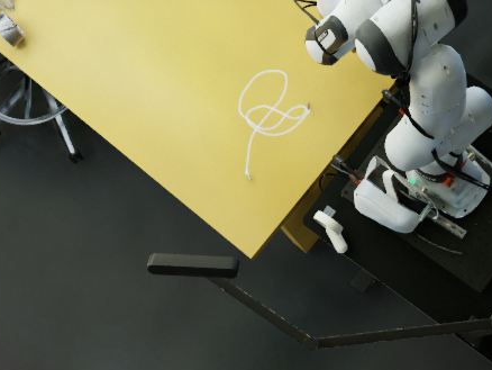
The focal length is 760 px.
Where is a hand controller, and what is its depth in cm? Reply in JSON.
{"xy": [329, 226], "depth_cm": 198.9}
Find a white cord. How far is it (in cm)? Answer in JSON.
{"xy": [256, 129], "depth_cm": 211.9}
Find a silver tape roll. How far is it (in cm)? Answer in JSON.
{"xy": [16, 37], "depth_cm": 220.6}
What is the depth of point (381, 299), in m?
3.01
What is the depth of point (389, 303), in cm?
300.5
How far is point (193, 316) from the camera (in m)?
3.11
